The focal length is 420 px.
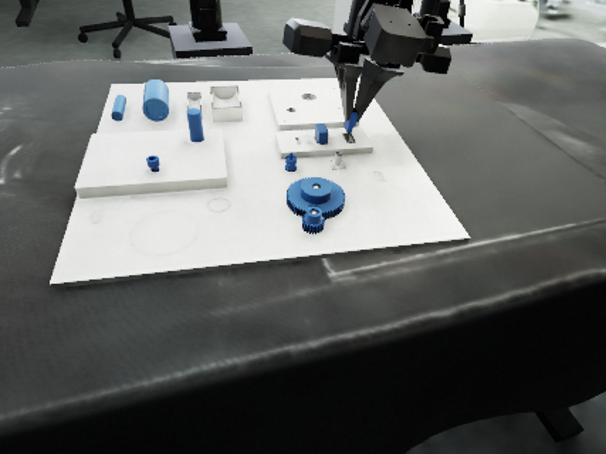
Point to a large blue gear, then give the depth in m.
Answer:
(325, 202), 0.428 m

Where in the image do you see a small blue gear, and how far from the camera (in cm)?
(315, 224), 40.2 cm

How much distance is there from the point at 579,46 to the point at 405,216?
0.767 metres

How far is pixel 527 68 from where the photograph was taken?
30.59 inches

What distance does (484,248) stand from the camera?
0.413m

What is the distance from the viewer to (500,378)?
0.484 metres

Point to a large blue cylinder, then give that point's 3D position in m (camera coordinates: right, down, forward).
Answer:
[158, 108], at (-0.185, -0.152, 0.539)

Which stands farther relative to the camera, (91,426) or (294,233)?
(294,233)

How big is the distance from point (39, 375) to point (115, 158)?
0.803 feet

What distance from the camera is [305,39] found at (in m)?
0.422

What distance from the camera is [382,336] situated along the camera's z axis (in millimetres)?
335

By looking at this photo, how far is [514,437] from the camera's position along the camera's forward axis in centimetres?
100.6

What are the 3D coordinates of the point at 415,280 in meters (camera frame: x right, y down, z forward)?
(0.102, 0.048, 0.377)

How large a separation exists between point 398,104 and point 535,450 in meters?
0.899

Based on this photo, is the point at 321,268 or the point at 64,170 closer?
the point at 321,268

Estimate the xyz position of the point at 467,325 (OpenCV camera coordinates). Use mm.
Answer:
(142, 85, 357)

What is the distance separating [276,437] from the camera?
15.03 inches

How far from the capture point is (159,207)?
1.396 feet

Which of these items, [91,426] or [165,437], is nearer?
[91,426]

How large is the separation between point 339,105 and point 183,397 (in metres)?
0.437
